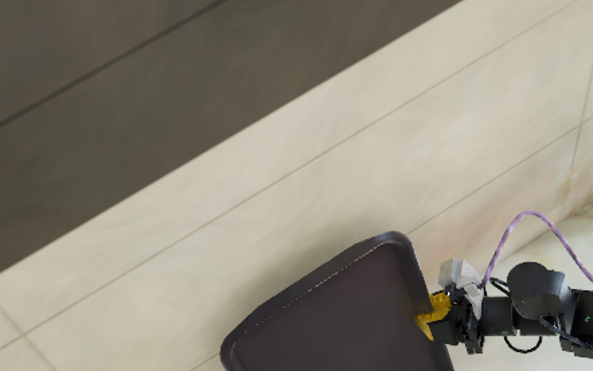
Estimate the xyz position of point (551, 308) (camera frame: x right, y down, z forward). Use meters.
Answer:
(0.338, 0.163, 1.227)

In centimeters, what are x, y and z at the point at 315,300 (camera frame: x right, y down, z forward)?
(2.6, 15.6, 124.1)

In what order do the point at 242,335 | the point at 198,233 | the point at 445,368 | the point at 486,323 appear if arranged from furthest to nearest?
the point at 445,368 → the point at 486,323 → the point at 242,335 → the point at 198,233

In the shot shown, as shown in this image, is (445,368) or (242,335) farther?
(445,368)

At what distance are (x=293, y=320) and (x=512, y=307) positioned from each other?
31.1 centimetres

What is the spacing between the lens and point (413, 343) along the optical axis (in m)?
1.39

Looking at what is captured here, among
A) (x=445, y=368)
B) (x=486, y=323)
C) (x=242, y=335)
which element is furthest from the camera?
(x=445, y=368)

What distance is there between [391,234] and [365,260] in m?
0.06

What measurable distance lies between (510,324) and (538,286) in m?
0.10

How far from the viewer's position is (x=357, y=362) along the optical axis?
1.34 metres

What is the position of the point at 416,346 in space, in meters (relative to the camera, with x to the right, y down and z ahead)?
(0.181, 0.244, 1.391)

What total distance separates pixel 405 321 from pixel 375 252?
0.520 ft

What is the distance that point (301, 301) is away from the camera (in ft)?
4.04

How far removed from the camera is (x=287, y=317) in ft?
4.04

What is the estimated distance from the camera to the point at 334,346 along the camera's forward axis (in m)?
1.30

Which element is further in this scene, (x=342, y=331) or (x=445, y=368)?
(x=445, y=368)

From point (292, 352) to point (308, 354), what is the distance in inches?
1.13

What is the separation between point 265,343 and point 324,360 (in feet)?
0.38

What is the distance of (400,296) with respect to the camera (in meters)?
1.32

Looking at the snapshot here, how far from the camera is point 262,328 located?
122.0 cm

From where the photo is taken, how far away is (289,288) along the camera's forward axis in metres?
1.18

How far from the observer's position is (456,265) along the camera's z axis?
1.28m
